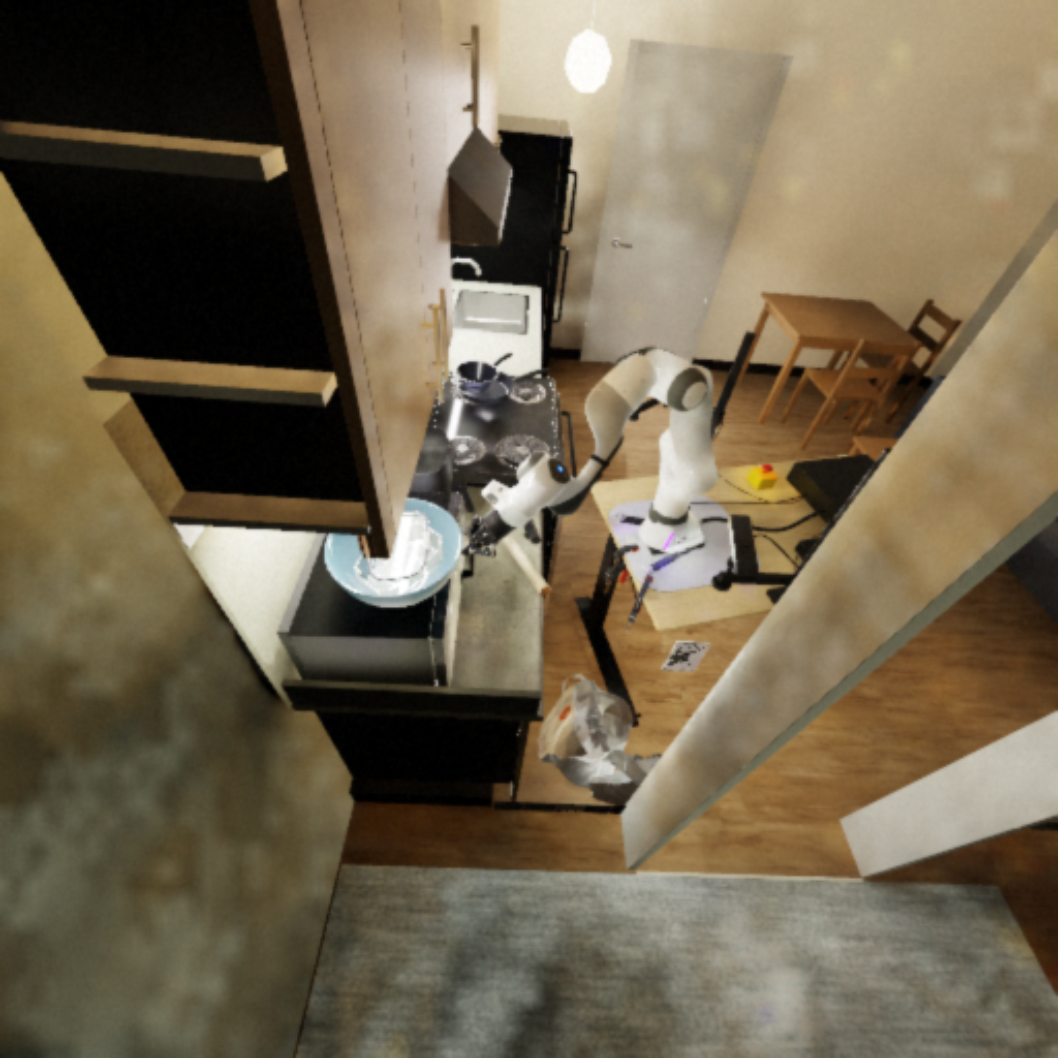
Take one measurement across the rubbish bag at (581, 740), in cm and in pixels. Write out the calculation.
Physical size ≈ 33.6 cm
Edges: (564, 774), (607, 692)
Apparent size = √((607 − 564)² + (774 − 692)²) = 93 px
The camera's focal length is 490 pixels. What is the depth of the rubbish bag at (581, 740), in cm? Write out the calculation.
Distance = focal length × physical size / apparent size = 490 × 33.6 / 93 = 177.0 cm
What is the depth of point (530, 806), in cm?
182.3
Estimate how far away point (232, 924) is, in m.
1.004
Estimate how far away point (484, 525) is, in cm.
122.1
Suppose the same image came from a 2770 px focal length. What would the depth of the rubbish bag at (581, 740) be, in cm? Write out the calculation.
Distance = focal length × physical size / apparent size = 2770 × 33.6 / 93 = 1000.8 cm
